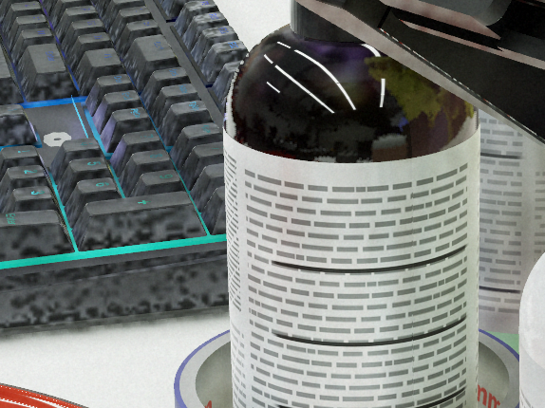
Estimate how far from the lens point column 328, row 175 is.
481 mm.
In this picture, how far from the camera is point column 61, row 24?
827 mm.
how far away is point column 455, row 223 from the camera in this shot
495 mm.
